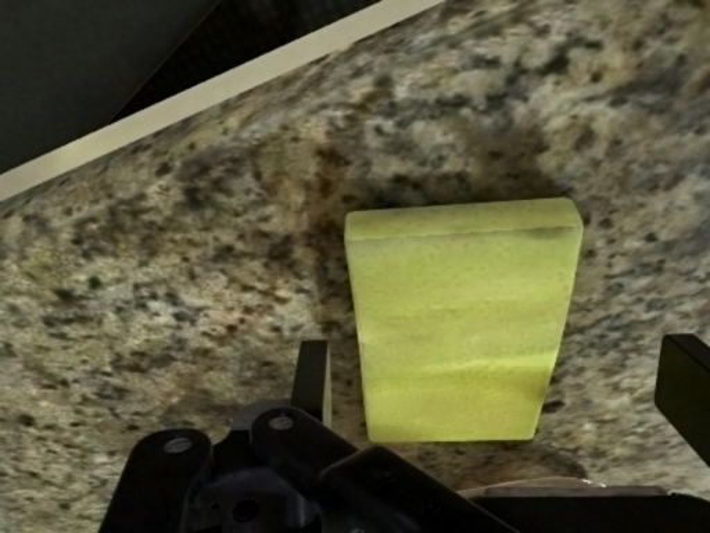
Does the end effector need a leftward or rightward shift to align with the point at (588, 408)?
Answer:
Easy: right.
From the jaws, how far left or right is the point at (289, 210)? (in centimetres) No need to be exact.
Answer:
6 cm left, more or less.
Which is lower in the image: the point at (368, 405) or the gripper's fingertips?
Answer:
In the image, the point at (368, 405) appears lower than the gripper's fingertips.
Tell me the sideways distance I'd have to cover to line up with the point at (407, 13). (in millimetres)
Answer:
About 20 mm left.
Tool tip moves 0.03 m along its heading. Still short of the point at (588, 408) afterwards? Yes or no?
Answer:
Yes
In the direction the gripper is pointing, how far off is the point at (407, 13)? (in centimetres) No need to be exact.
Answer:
7 cm.
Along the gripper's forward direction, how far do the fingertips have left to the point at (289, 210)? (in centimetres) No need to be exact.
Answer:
2 cm along the approach axis.
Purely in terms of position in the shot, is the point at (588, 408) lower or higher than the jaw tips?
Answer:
In the shot, the point at (588, 408) appears lower than the jaw tips.
